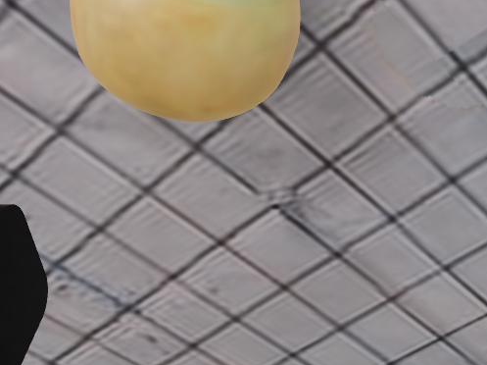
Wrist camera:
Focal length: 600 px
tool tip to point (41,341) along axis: 155 millimeters
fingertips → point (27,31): 197 millimeters
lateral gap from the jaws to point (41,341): left: 163 millimeters
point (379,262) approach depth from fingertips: 155 millimeters
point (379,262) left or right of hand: right
